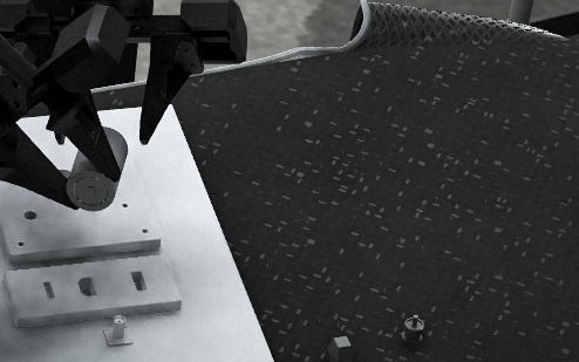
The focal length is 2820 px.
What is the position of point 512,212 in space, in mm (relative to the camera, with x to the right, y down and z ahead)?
(166, 24, 2094)

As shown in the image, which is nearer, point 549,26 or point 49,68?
point 49,68

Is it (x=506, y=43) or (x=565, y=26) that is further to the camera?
(x=565, y=26)

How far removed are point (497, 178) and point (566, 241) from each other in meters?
0.082

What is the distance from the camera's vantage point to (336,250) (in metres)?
2.040

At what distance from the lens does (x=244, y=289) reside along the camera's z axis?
78.26 inches

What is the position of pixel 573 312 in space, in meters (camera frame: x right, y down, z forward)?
(0.203, 0.094, 2.017)

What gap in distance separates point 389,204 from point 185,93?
191mm

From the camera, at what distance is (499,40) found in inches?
88.74

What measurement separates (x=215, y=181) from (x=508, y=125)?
0.244 metres

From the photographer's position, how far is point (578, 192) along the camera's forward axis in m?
2.120

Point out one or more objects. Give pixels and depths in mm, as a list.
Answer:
- thick grey cylinder (95,188): 1905 mm

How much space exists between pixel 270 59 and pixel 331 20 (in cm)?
139.2

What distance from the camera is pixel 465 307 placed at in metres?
2.008

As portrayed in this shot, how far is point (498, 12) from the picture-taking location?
3641 millimetres

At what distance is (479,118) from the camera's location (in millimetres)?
2177

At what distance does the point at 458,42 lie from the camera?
2.246 m

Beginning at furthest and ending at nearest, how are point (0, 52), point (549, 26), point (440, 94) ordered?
point (549, 26)
point (440, 94)
point (0, 52)
